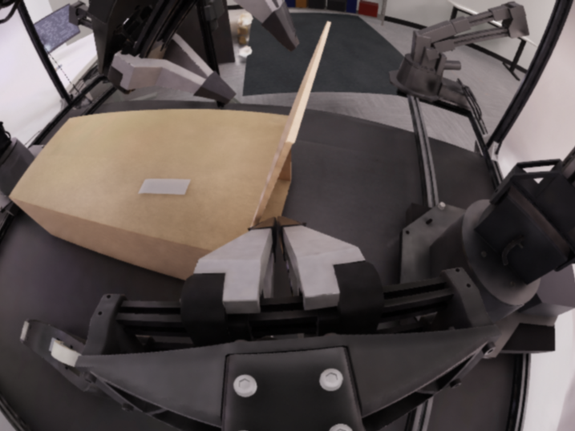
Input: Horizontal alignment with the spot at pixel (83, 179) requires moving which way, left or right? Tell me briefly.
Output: Hmm, left.
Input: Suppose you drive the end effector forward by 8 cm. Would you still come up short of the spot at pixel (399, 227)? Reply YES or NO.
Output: YES.
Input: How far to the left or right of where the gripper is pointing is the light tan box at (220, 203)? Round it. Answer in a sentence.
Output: My estimate is 5 cm to the left.
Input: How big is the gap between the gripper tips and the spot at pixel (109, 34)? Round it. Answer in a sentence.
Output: It's 17 cm.
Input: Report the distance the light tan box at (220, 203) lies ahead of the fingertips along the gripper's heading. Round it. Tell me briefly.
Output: 6 cm in the pointing direction.
